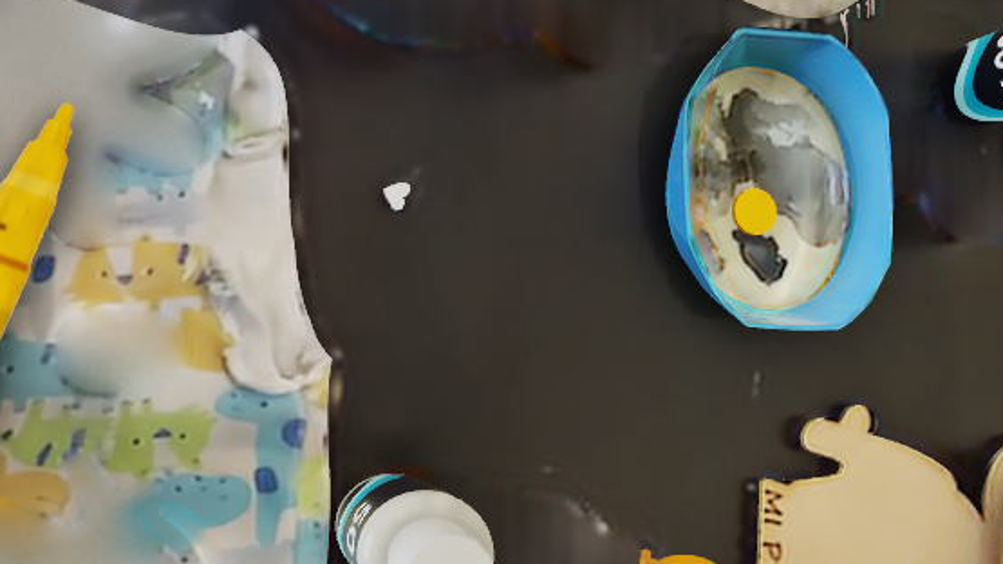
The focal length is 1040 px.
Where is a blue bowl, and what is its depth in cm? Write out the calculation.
Location: (834, 169)
Endpoints: (773, 328), (788, 29)
Apparent size = sqrt((788 - 773)^2 + (328 - 29)^2) = 299 px
Real size: about 10.4 cm
Distance = focal length * real size / apparent size = 1040 * 10.4 / 299 = 36.2 cm
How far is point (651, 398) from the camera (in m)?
0.359
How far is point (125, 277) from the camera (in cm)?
30.4
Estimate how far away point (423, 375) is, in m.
0.334
